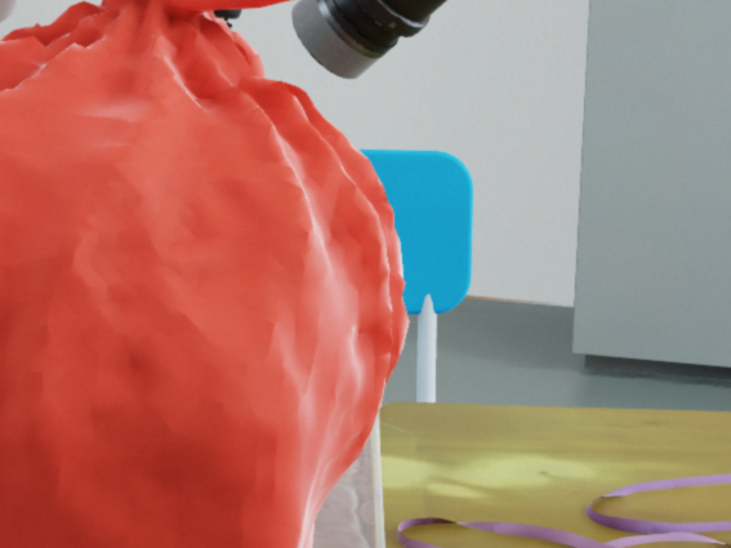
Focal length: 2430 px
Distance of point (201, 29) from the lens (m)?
1.30 m
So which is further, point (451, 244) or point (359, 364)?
point (451, 244)
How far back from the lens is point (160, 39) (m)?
1.28 m
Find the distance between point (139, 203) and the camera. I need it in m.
1.19 m
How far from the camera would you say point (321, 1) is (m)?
1.82 m
